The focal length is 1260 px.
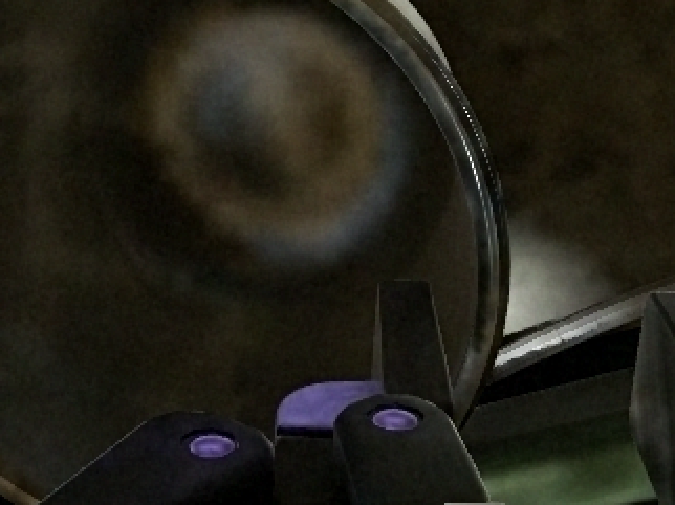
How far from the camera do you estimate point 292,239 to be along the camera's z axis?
0.270m

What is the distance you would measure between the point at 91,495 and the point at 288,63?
0.159 metres

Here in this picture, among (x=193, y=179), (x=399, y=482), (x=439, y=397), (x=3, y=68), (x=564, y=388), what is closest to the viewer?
(x=399, y=482)

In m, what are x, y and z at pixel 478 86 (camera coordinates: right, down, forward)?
(0.028, -0.033, 0.253)

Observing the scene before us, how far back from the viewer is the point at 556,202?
0.850 feet

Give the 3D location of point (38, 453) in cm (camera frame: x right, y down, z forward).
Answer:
(-5.1, 3.5, 21.4)

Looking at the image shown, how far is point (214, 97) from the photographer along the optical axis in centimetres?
26.2

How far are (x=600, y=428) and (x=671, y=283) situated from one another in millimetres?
43

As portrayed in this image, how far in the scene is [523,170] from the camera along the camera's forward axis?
0.846 ft

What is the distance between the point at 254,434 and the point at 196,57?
151 mm

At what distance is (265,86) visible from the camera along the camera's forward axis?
25.9cm

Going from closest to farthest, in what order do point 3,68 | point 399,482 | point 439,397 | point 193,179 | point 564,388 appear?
point 399,482 < point 439,397 < point 3,68 < point 564,388 < point 193,179

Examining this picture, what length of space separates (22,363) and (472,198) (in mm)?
94

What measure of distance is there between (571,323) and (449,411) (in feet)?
0.442

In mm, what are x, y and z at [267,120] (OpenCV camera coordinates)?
(-15, -27, 261)

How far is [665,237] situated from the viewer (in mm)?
258

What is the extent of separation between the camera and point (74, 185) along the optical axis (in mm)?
257

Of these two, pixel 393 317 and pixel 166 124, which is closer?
pixel 393 317

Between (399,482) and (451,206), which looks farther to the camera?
(451,206)

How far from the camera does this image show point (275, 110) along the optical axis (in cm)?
26.0

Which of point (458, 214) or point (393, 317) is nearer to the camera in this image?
point (393, 317)

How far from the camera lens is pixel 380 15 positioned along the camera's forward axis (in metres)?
0.170
